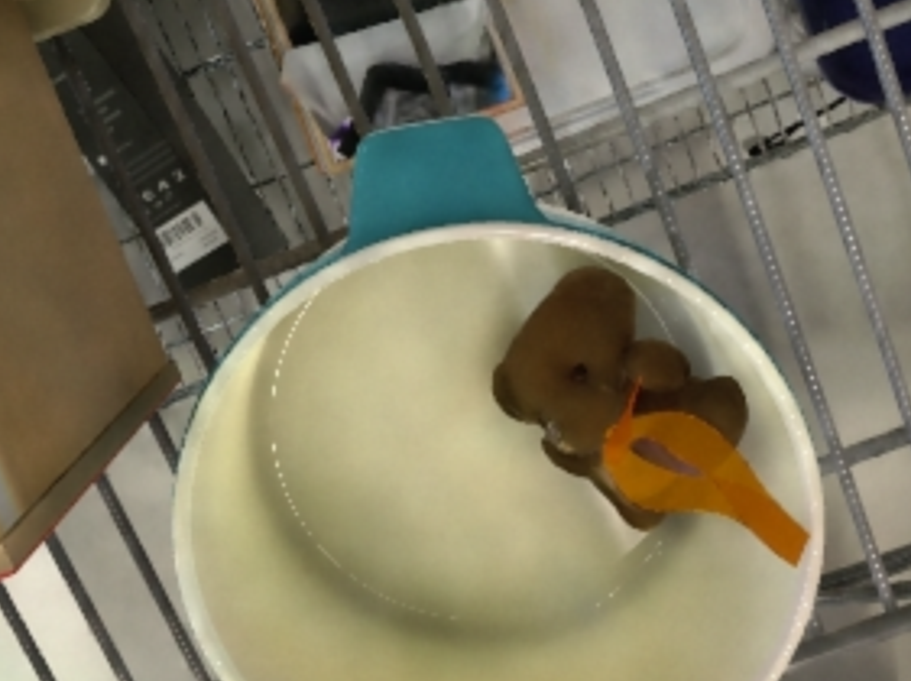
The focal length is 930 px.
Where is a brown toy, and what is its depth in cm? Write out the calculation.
Pixel: (594, 410)
Edge pixels: (528, 316), (797, 561)
Apparent span = √((797 - 528)² + (561 - 316)²) = 364 px
Actual span ≈ 7.3 cm
Depth = focal length · actual span / apparent span = 930 · 7.3 / 364 = 18.7 cm
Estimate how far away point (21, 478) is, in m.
0.15
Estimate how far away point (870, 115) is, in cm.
79.7
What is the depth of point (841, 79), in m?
0.58
